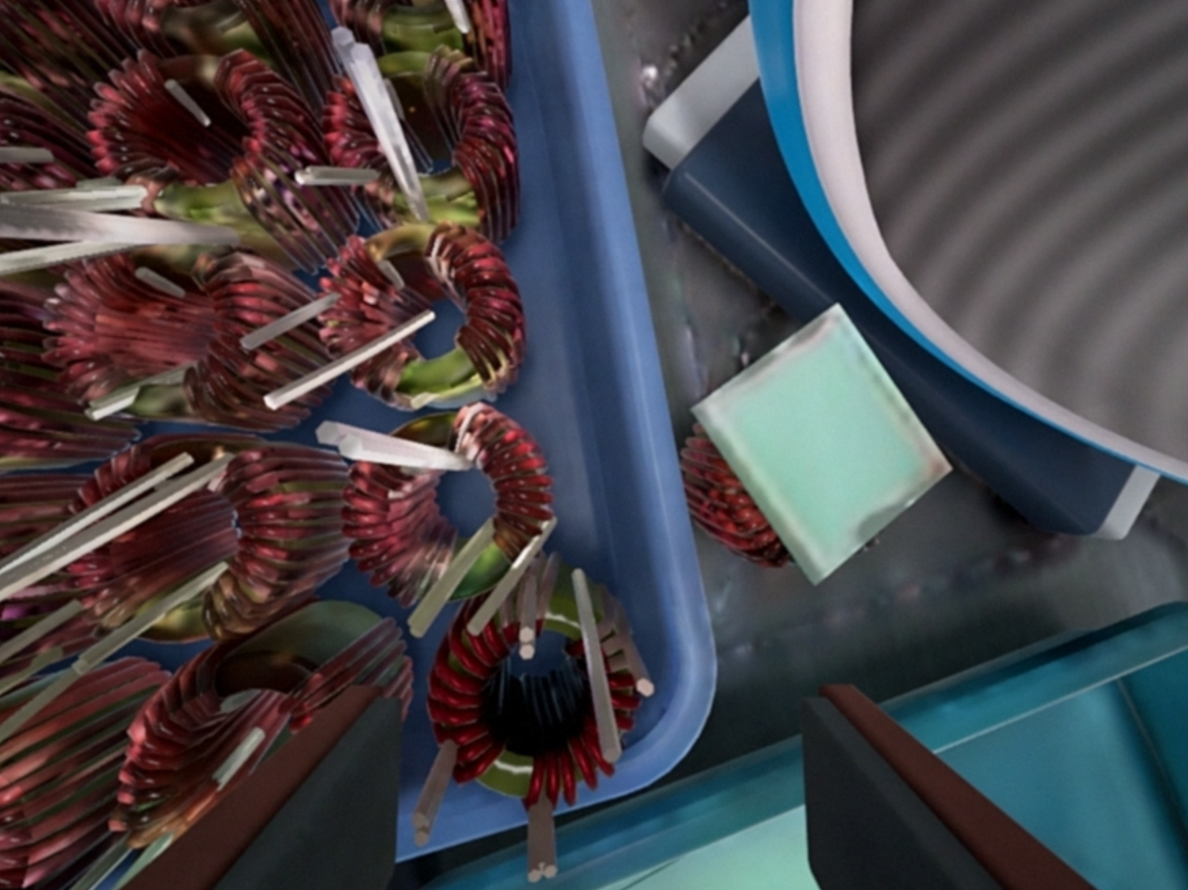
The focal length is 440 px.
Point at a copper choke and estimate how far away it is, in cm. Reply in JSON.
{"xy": [370, 283], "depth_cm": 9.7}
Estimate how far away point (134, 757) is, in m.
0.08
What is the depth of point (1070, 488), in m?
0.13
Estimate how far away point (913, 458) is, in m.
0.10
